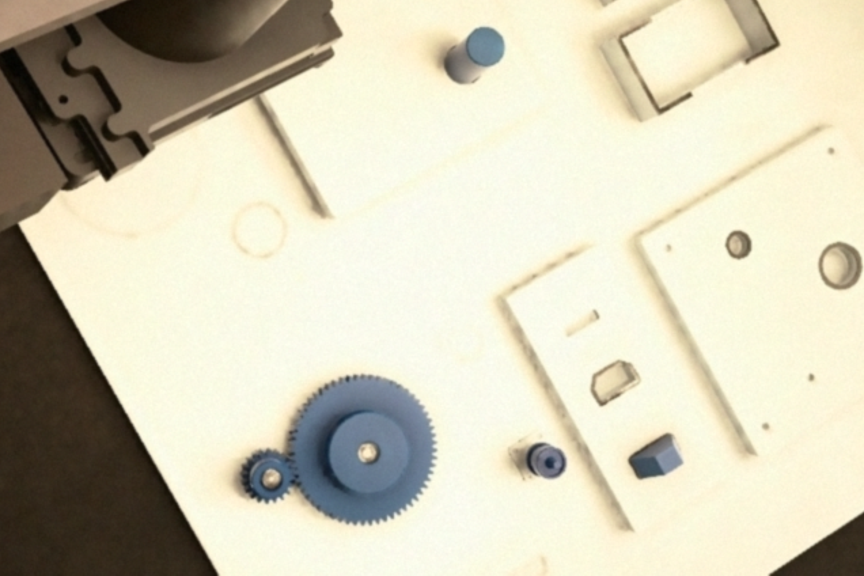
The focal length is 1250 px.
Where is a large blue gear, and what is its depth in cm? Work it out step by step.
Position in the image: (334, 472)
Edges: (362, 373), (362, 525)
Span in pixels = 525 - 373 = 152 px
Actual span ≈ 6.2 cm
Depth = focal length × actual span / span in pixels = 1250 × 6.2 / 152 = 51.0 cm
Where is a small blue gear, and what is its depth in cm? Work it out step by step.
Position in the image: (266, 459)
Edges: (252, 457), (283, 496)
Span in pixels = √((283 - 252)² + (496 - 457)²) = 50 px
Actual span ≈ 2.1 cm
Depth = focal length × actual span / span in pixels = 1250 × 2.1 / 50 = 52.5 cm
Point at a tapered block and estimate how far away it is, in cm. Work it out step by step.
Position in the image: (662, 462)
Edges: (637, 472), (678, 448)
Span in pixels = √((678 - 637)² + (472 - 448)²) = 48 px
Actual span ≈ 2.0 cm
Depth = focal length × actual span / span in pixels = 1250 × 2.0 / 48 = 52.1 cm
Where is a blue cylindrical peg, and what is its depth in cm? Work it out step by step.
Position in the image: (488, 53)
Edges: (461, 40), (487, 70)
Span in pixels = √((487 - 461)² + (70 - 40)²) = 40 px
Actual span ≈ 1.6 cm
Depth = focal length × actual span / span in pixels = 1250 × 1.6 / 40 = 50.0 cm
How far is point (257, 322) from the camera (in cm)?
52.3
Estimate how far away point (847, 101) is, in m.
0.576
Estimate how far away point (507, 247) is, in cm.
54.3
